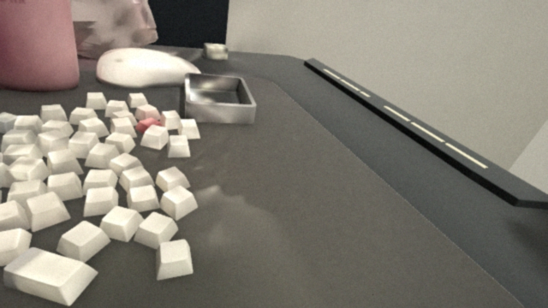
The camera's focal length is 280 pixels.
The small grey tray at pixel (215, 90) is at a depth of 14.7 inches.
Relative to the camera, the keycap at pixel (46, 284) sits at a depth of 4.9 inches.
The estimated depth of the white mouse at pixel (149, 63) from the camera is 13.5 inches.
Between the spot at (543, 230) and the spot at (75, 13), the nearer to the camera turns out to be the spot at (543, 230).
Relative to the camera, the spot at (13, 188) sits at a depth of 6.7 inches.
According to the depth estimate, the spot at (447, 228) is 9.0 inches from the camera.
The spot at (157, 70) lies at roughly 13.6 inches from the camera.
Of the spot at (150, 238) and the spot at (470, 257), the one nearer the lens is the spot at (150, 238).
